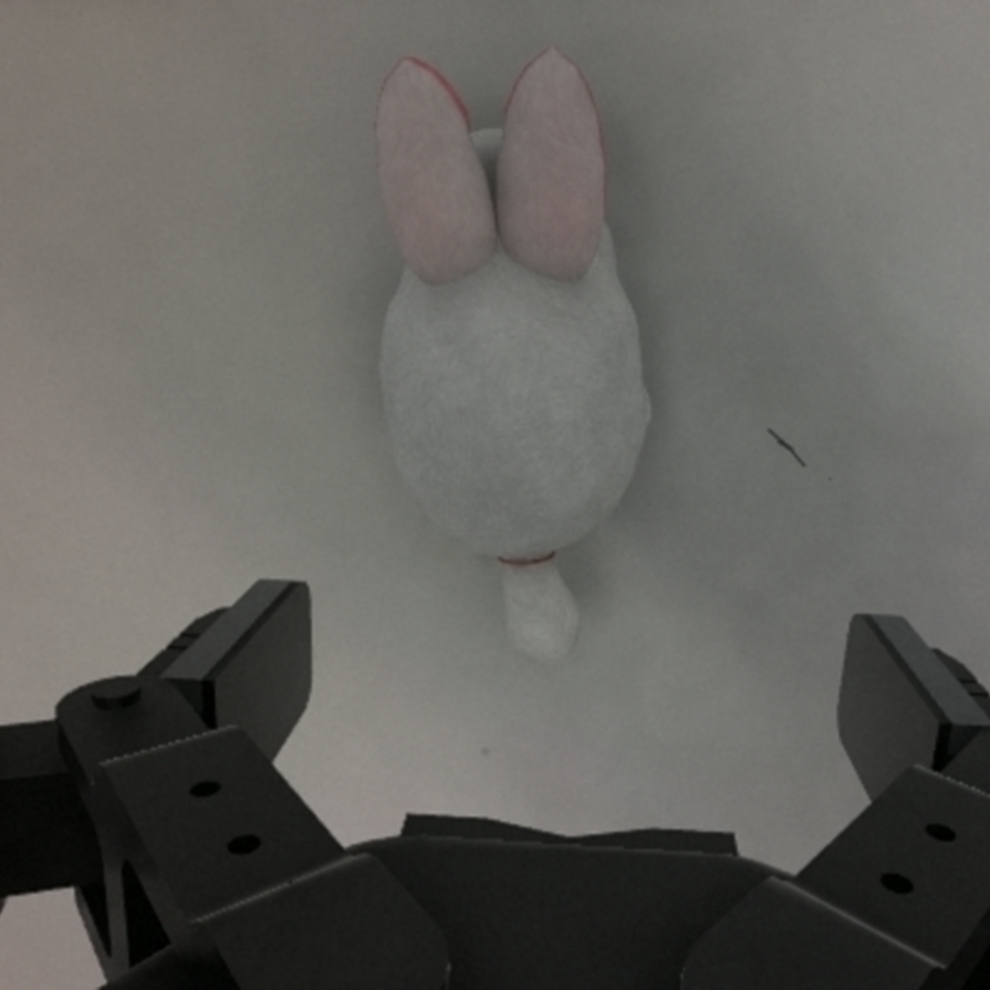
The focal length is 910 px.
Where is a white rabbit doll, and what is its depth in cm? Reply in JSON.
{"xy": [535, 434], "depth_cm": 24.2}
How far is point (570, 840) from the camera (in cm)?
8.4
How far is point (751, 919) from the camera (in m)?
0.06
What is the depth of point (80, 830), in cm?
9.7
